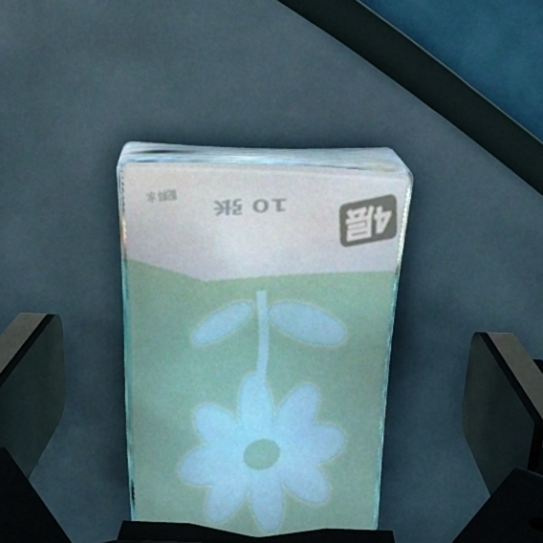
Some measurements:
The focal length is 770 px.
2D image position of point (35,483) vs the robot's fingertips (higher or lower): lower
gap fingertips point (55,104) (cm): 7
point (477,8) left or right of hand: right
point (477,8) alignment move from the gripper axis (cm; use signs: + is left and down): [-4, -7]
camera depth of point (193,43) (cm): 15
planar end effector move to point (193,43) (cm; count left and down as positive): [1, -6]
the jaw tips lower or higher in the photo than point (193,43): lower
